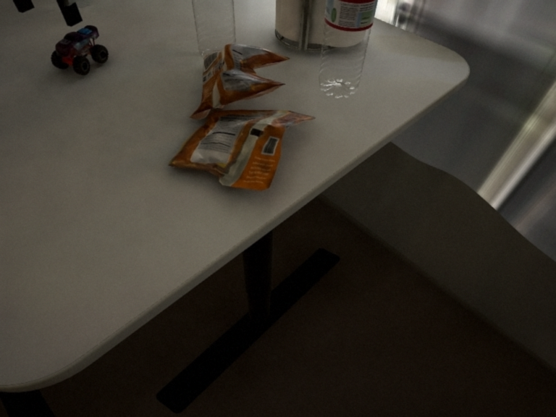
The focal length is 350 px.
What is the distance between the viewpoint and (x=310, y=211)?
1.35 m

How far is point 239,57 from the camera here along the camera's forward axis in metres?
0.48

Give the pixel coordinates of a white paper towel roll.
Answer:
[283, 19]

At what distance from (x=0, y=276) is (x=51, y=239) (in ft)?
0.17

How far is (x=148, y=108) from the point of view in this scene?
50.2cm

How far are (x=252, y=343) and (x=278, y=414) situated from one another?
191 millimetres

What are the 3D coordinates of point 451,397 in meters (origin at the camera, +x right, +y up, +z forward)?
(0.469, -0.510, 0.957)

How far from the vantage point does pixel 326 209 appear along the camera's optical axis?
135.9cm

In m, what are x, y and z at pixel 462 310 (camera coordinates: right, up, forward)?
(0.582, -0.323, 1.114)

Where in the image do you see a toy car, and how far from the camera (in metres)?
[100,54], 0.564 metres

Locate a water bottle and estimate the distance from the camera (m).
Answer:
[347, 70], 0.492 m

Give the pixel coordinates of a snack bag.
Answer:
[213, 148]

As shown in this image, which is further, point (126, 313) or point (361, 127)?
point (361, 127)

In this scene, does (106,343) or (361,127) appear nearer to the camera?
(106,343)

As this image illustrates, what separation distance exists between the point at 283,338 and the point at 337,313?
18.5 centimetres

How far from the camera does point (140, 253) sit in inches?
13.84

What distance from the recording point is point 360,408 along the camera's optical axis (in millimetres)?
933

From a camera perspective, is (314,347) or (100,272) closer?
(100,272)

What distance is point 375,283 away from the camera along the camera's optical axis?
116.6cm

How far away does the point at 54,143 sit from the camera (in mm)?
449

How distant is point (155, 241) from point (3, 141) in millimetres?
268
